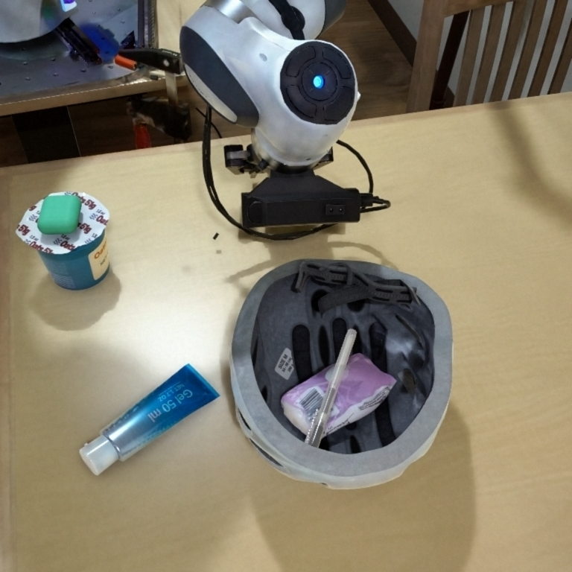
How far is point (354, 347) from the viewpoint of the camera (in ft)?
2.25

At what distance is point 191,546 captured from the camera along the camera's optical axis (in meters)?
0.59

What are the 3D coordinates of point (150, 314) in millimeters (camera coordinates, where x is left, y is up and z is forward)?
(161, -34, 744)

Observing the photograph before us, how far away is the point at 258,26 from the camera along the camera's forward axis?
1.789 ft

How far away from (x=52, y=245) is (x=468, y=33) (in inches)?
34.80

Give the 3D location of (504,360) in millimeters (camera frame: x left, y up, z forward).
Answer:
(-256, -87, 730)

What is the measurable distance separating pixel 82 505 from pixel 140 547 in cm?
7.2

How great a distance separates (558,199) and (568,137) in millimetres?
152

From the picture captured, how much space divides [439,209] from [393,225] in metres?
0.08

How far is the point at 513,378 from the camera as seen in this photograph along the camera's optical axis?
0.72m

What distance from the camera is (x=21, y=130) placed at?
105.6cm

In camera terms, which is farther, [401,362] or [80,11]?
[80,11]

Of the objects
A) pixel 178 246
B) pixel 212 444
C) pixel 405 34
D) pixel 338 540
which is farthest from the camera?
pixel 405 34

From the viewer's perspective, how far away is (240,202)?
2.841ft

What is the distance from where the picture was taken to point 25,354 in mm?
703

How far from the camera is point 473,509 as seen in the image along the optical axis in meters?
0.62

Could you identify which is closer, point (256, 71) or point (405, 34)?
point (256, 71)

